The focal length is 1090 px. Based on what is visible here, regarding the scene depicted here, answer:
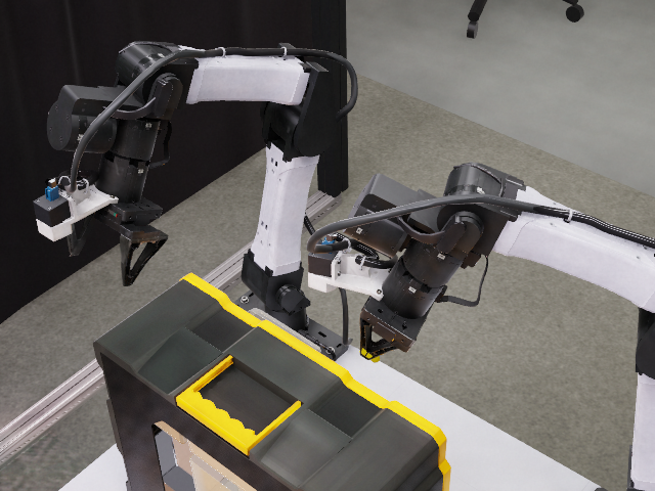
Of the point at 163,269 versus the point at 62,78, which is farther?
the point at 163,269

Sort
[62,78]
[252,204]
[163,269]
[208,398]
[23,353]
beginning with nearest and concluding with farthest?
[208,398] → [62,78] → [23,353] → [163,269] → [252,204]

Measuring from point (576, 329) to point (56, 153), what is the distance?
1.270 metres

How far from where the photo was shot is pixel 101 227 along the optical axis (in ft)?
8.919

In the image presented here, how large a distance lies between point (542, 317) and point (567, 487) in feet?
3.823

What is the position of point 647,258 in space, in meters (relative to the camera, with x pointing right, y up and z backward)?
(0.314, -0.013, -1.070)

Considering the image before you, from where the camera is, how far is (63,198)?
1.245 metres

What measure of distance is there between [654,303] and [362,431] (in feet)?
1.054

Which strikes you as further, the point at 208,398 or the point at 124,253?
the point at 124,253

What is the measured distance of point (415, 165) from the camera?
305.7 cm

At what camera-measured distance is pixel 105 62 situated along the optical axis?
2.473 m

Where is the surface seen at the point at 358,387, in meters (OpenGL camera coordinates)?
(0.034, -0.154, -1.181)

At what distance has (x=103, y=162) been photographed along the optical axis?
129.3 centimetres

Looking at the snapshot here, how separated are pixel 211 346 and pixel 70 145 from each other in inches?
10.86

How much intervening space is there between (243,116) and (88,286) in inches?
24.97

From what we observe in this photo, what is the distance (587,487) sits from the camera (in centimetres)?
144.5

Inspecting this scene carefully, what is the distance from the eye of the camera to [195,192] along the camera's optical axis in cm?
295.0

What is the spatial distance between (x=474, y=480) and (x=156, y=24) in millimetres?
1522

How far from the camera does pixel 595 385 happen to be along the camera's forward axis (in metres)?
2.419

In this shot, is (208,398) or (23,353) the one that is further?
(23,353)

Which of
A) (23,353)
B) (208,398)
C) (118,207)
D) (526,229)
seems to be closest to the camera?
(526,229)

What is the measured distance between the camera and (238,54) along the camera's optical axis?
1335 millimetres

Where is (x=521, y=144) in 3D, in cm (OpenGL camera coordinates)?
(55.6, 28.9, -312.0)
